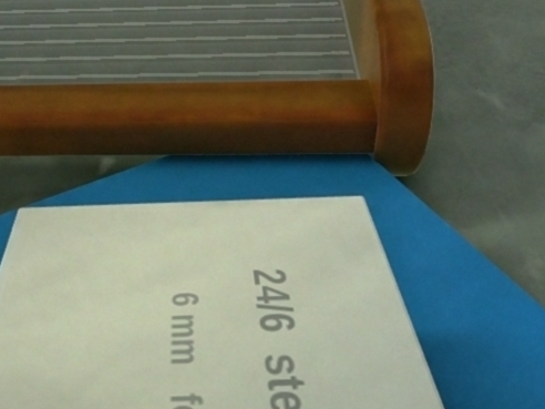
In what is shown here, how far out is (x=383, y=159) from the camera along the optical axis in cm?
19.0

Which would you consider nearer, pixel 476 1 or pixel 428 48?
pixel 428 48

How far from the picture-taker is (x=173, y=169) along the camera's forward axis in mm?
188

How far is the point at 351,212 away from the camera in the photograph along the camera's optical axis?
13.3 centimetres

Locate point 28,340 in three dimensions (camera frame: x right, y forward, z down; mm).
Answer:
(-32, 104, 18)

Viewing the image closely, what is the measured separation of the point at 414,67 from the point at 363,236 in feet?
0.215

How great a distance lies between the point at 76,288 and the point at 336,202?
0.046 m

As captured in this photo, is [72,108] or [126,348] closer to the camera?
[126,348]

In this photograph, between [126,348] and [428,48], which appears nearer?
[126,348]

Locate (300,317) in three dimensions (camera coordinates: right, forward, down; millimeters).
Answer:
(4, 110, 15)

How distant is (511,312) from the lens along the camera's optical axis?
0.160 m

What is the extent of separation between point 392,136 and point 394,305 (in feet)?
0.255

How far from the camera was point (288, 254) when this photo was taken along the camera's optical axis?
12.3cm

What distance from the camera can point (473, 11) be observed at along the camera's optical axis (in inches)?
10.89

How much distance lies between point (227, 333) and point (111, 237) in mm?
29

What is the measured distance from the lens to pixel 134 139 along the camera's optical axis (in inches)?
7.29

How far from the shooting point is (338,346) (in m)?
0.106
